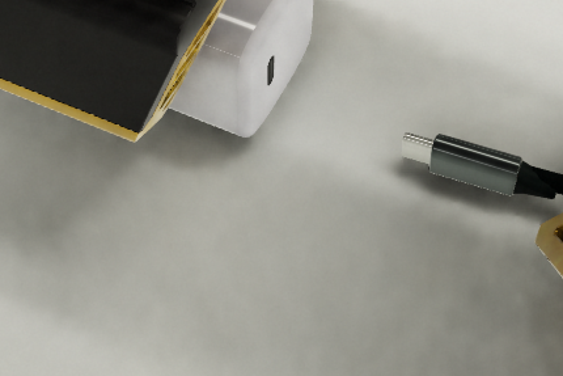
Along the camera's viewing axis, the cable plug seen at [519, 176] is 22.6 centimetres out.
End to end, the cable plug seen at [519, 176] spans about 3.3 centimetres.
